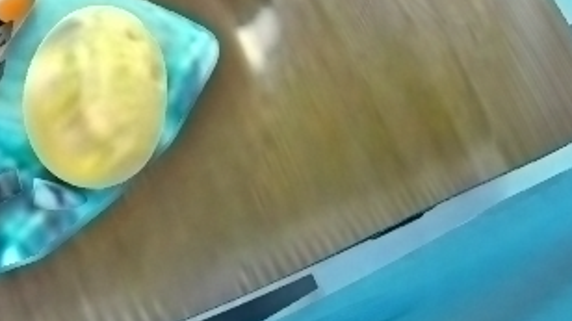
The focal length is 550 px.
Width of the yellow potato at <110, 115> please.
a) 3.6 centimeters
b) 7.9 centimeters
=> a)
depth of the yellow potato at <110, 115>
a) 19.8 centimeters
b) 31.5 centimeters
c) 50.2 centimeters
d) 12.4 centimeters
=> d)
